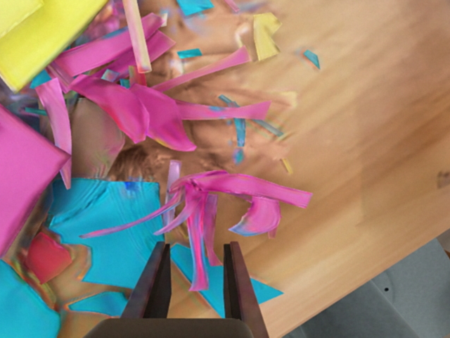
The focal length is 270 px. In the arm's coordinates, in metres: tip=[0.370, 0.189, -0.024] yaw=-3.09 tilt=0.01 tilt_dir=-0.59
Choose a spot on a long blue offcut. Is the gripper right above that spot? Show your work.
Long blue offcut: at (112, 300)
Where the gripper would land: (199, 246)
Gap right in the image ≈ -0.053 m
Gap up in the image ≈ -0.033 m
Image right, in the arm's axes = (cos(yaw), sin(yaw)) = (cos(-3.09), sin(-3.09)) = (-0.999, -0.052)
Image up, in the arm's axes = (-sin(yaw), cos(yaw)) = (0.052, -0.999)
Move = gap right × image right + gap up × image up = -0.053 × (-0.999, -0.052) + (-0.033) × (0.052, -0.999) = (0.051, 0.036) m
Target = tip + move = (0.370, 0.189) + (0.051, 0.036) = (0.421, 0.225) m
Distance to move = √(0.051² + 0.036²) = 0.062 m
Lined up (within 0.02 m)? 0.062 ≥ 0.02, so no
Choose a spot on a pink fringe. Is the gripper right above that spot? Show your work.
Pink fringe: at (154, 116)
Where the gripper would land: (199, 246)
Gap right in the image ≈ -0.020 m
Gap up in the image ≈ 0.075 m
Image right, in the arm's axes = (cos(yaw), sin(yaw)) = (cos(-3.09), sin(-3.09)) = (-0.999, -0.052)
Image up, in the arm's axes = (-sin(yaw), cos(yaw)) = (0.052, -0.999)
Move = gap right × image right + gap up × image up = -0.020 × (-0.999, -0.052) + 0.075 × (0.052, -0.999) = (0.024, -0.074) m
Target = tip + move = (0.370, 0.189) + (0.024, -0.074) = (0.394, 0.115) m
Distance to move = √(0.024² + (-0.074)²) = 0.078 m
Lined up (within 0.02 m)? 0.078 ≥ 0.02, so no
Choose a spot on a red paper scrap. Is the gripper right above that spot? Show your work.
Red paper scrap: at (43, 258)
Where the gripper would land: (199, 246)
Gap right in the image ≈ -0.089 m
Gap up in the image ≈ -0.004 m
Image right, in the arm's axes = (cos(yaw), sin(yaw)) = (cos(-3.09), sin(-3.09)) = (-0.999, -0.052)
Image up, in the arm's axes = (-sin(yaw), cos(yaw)) = (0.052, -0.999)
Move = gap right × image right + gap up × image up = -0.089 × (-0.999, -0.052) + (-0.004) × (0.052, -0.999) = (0.089, 0.009) m
Target = tip + move = (0.370, 0.189) + (0.089, 0.009) = (0.459, 0.198) m
Distance to move = √(0.089² + 0.009²) = 0.089 m
Lined up (within 0.02 m)? 0.089 ≥ 0.02, so no
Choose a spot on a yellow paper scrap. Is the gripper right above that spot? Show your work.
Yellow paper scrap: at (266, 43)
Where the gripper would land: (199, 246)
Gap right in the image ≈ 0.034 m
Gap up in the image ≈ 0.109 m
Image right, in the arm's axes = (cos(yaw), sin(yaw)) = (cos(-3.09), sin(-3.09)) = (-0.999, -0.052)
Image up, in the arm's axes = (-sin(yaw), cos(yaw)) = (0.052, -0.999)
Move = gap right × image right + gap up × image up = 0.034 × (-0.999, -0.052) + 0.109 × (0.052, -0.999) = (-0.028, -0.111) m
Target = tip + move = (0.370, 0.189) + (-0.028, -0.111) = (0.342, 0.078) m
Distance to move = √((-0.028)² + (-0.111)²) = 0.114 m
Lined up (within 0.02 m)? 0.114 ≥ 0.02, so no
